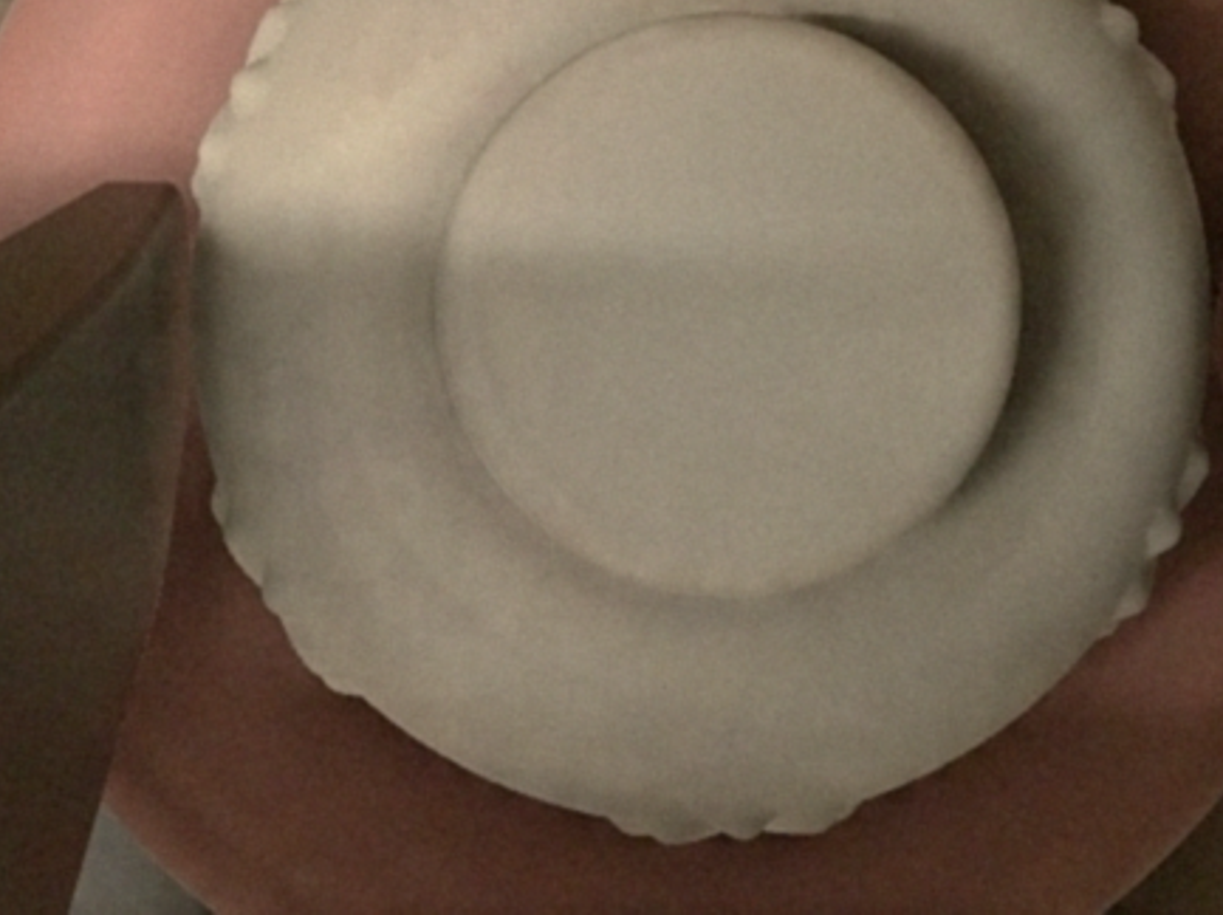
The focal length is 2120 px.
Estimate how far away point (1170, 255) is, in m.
0.102
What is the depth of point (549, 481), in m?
0.091
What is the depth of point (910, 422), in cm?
9.2
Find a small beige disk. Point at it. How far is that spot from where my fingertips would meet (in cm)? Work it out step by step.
Where the fingertips would meet: pixel (695, 277), depth ≈ 11.4 cm
Small beige disk: pixel (795, 249), depth ≈ 9.2 cm
Forward = object depth - fingertip depth = 9.2 - 11.4 = -2.2 cm
Right of the fingertips ≈ 0.3 cm
Down from the fingertips ≈ -0.2 cm
Total distance = √(forward² + right² + down²) = √((-2.2)² + 0.3² + (-0.2)²) = 2.2 cm
